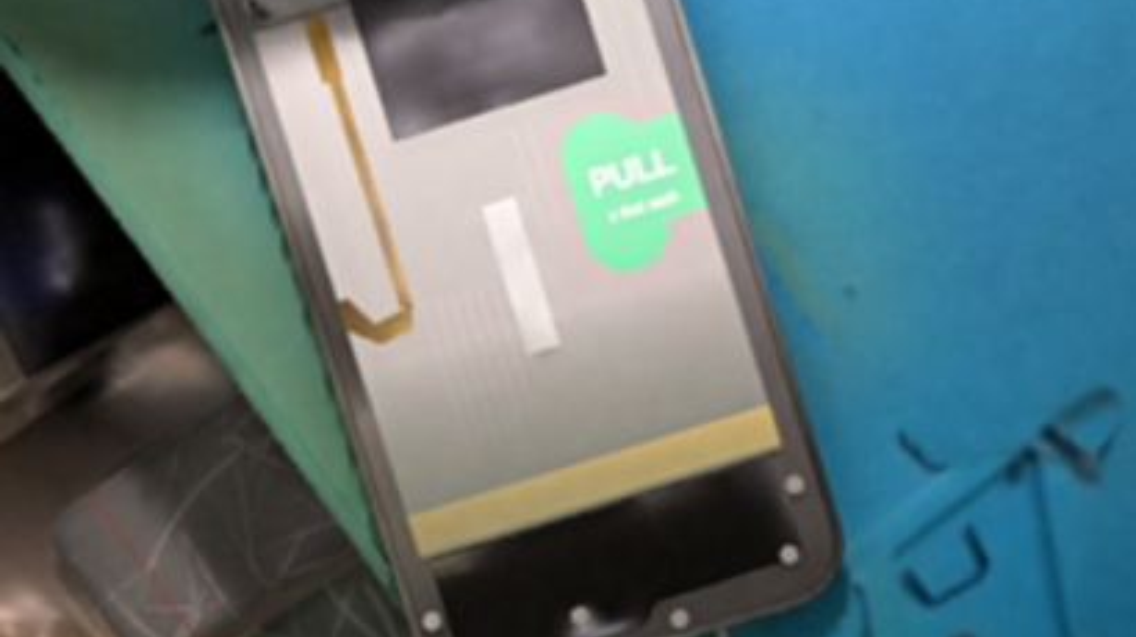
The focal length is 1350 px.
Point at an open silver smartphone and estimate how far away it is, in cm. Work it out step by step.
Pixel: (555, 101)
Edge pixels: (302, 288), (728, 157)
Apparent size = sqrt((728 - 302)^2 + (288 - 157)^2) = 446 px
True size ≈ 7.0 cm
Distance from the camera = focal length * true size / apparent size = 1350 * 7.0 / 446 = 21.2 cm
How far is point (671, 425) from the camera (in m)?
0.212
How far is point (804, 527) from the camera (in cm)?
21.4
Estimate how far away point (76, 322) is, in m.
0.299
